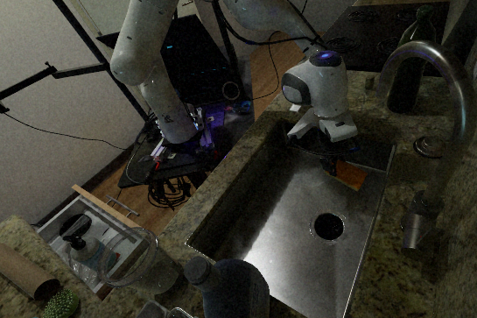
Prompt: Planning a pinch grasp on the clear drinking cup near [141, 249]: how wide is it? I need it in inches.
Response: 4.2

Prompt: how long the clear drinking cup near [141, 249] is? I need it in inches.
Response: 6.6

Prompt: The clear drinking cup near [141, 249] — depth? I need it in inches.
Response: 19.1

